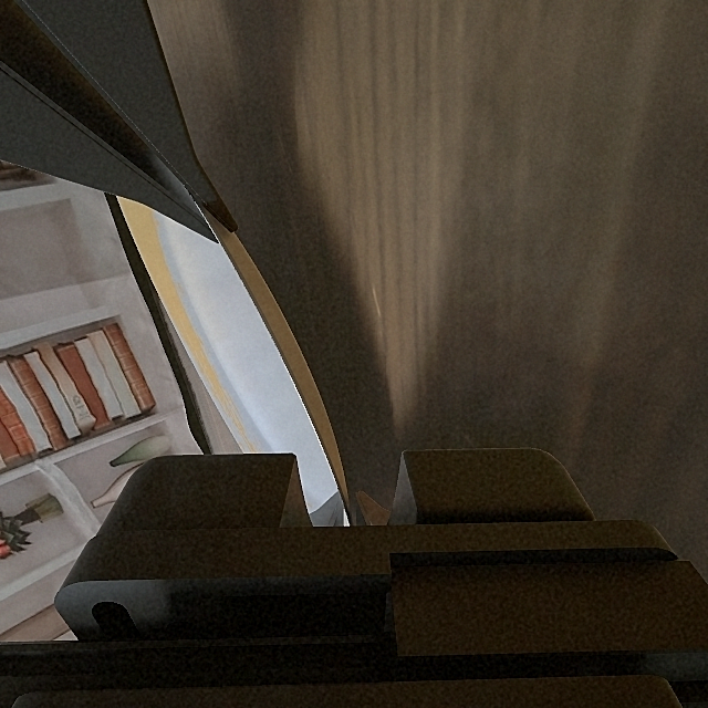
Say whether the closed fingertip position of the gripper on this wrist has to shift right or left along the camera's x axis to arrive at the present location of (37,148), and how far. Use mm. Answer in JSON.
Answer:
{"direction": "left", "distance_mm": 61}

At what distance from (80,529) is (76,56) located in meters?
0.724

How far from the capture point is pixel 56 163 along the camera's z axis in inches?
3.31

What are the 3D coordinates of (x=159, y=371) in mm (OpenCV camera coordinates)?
(-283, 25, 587)

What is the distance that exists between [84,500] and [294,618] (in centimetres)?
70.7

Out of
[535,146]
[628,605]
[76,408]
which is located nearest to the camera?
[628,605]

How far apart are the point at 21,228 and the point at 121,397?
237 millimetres

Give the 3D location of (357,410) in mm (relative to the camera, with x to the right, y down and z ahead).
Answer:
(2, 22, 158)

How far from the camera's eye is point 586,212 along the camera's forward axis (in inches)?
2.48

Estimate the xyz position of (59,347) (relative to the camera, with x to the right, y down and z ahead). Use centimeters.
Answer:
(-37.7, -0.8, 51.7)

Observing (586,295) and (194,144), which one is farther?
(194,144)

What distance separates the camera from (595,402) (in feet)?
0.240

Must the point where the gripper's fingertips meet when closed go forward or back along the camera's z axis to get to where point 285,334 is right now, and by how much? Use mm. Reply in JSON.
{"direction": "back", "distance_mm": 30}

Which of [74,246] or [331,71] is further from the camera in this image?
[74,246]

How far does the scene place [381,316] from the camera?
12.1 cm

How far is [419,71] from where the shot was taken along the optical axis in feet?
0.259

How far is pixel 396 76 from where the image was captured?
84 mm

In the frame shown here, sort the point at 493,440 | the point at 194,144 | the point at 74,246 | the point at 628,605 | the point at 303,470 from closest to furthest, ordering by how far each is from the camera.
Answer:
1. the point at 628,605
2. the point at 493,440
3. the point at 194,144
4. the point at 303,470
5. the point at 74,246

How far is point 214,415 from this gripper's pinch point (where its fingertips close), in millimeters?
408

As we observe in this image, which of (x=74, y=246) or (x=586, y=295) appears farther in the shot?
(x=74, y=246)

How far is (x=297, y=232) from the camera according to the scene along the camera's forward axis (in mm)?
146

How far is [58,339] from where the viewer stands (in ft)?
1.681

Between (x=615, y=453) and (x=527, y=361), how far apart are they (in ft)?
0.074

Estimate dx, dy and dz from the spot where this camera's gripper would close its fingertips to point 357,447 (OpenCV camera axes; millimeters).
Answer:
(4, -18, 13)

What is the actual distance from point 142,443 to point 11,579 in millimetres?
258

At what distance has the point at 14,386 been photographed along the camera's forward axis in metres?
0.505

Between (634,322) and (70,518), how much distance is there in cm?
74.9
